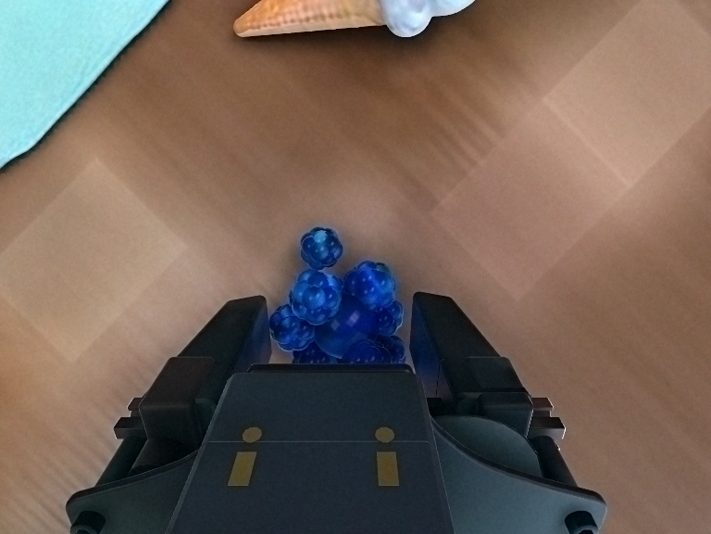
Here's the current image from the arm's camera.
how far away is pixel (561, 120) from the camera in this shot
~6.4in

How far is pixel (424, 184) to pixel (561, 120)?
~2.4in

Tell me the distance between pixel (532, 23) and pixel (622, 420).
~6.4in

